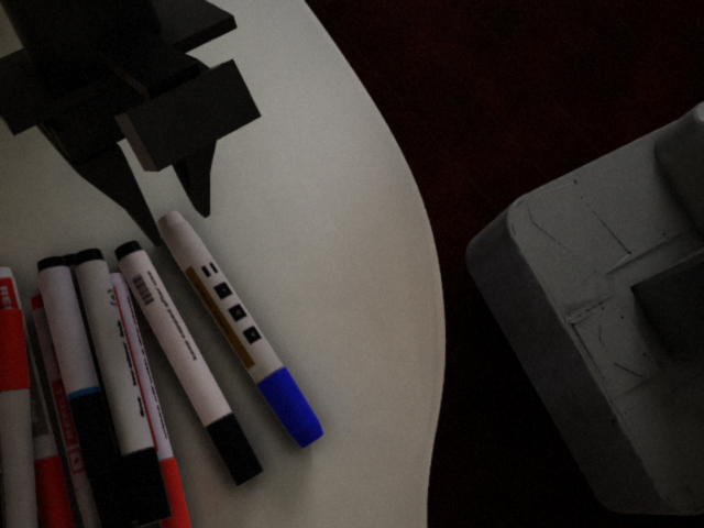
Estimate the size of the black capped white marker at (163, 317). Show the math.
Physical size ≈ 10.4 cm
Endpoints: (124, 244), (218, 420)
Apparent size = √((218 - 124)² + (420 - 244)²) = 200 px
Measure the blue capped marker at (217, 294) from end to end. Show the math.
Physical size ≈ 10.2 cm
Endpoints: (165, 214), (269, 374)
Apparent size = √((269 - 165)² + (374 - 214)²) = 191 px
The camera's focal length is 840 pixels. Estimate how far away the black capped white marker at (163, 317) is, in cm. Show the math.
Distance = focal length × physical size / apparent size = 840 × 10.4 / 200 = 43.7 cm
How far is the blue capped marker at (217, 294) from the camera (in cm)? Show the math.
Distance = focal length × physical size / apparent size = 840 × 10.2 / 191 = 44.9 cm
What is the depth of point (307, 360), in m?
0.455
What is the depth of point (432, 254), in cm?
48.6
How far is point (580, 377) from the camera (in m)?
1.184
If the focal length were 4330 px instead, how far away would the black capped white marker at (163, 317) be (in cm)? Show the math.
Distance = focal length × physical size / apparent size = 4330 × 10.4 / 200 = 225.2 cm
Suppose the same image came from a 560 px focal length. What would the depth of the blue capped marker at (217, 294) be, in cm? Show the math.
Distance = focal length × physical size / apparent size = 560 × 10.2 / 191 = 29.9 cm
